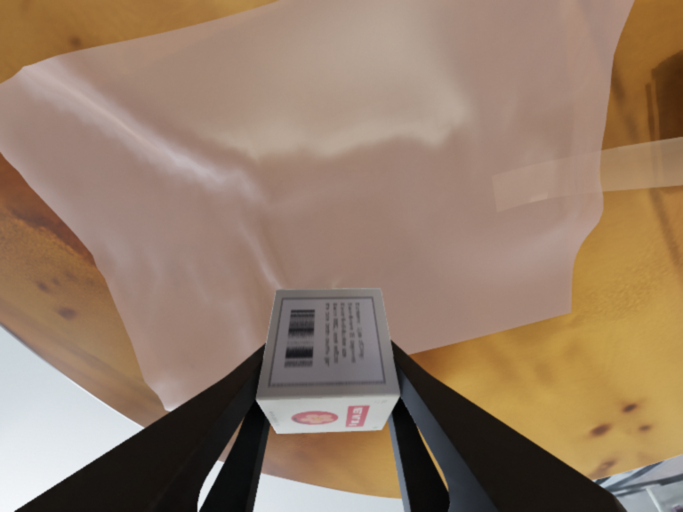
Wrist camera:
Work out how far the clear tape strip located at (658, 172) is from the camera's viewpoint. Measure in millimetres. -> approximately 104 mm
How far is the small white box located at (325, 340) located from point (357, 339), in millimetres? -> approximately 11 mm
Looking at this photo, what's the depth of the small white box located at (325, 340), in millimetres? -> approximately 92 mm
Depth to point (357, 339), please. Measure in millimetres. -> approximately 92 mm
Estimate depth: point (393, 488). Measure in millimetres. -> approximately 225 mm
Which has the larger distance to the camera, point (378, 330) or point (410, 404)? -> point (378, 330)
Where along the depth axis is point (22, 303), counting from the camera, in millimetres? -> approximately 146 mm
What is the distance between the camera and point (669, 358), in millimetres? -> approximately 177 mm
